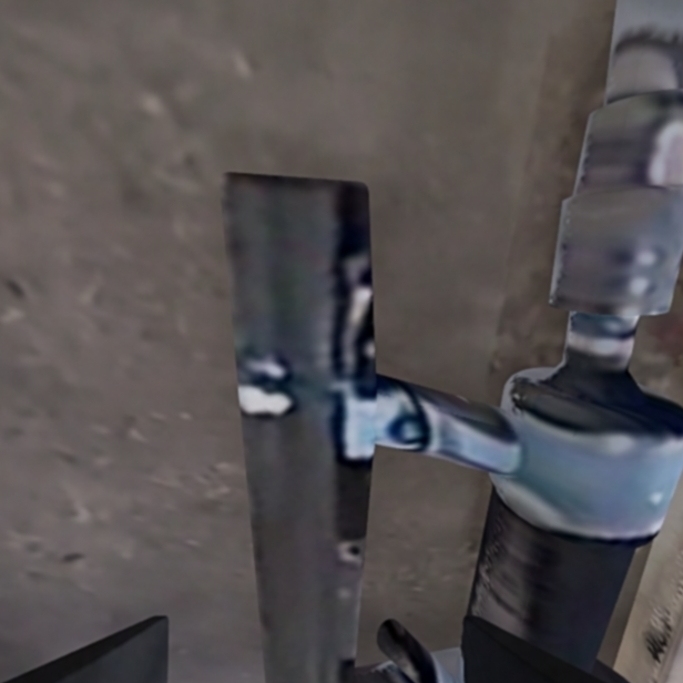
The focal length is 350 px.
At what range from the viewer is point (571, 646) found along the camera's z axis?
95 millimetres

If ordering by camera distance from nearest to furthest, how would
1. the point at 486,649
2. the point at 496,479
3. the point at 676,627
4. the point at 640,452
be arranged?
the point at 486,649
the point at 640,452
the point at 496,479
the point at 676,627

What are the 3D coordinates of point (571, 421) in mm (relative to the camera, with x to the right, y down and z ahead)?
(53, 20, 83)

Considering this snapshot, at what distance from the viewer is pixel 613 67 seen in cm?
7.9

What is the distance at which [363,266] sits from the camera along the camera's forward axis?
7.5cm

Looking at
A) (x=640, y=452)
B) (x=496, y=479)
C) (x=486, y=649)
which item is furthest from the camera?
(x=496, y=479)

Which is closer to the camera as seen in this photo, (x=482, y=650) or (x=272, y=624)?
(x=482, y=650)

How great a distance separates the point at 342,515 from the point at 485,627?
0.129 ft

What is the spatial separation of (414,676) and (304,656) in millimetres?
41

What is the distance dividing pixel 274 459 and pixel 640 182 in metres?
0.099

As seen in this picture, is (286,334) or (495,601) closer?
(286,334)

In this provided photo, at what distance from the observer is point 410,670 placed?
11.2 cm

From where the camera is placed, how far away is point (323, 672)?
0.340 feet

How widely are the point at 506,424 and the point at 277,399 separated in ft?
0.192

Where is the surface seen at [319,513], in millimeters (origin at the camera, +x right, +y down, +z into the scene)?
(-6, 46, 89)

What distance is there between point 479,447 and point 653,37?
0.090m

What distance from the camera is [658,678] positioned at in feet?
0.462

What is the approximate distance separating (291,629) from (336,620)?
13mm

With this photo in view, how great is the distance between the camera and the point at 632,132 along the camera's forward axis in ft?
0.246

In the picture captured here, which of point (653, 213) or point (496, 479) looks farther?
point (496, 479)

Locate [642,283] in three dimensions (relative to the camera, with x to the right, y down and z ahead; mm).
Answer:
(63, -11, 78)

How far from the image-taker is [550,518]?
8.8 cm

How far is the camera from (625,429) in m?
0.078
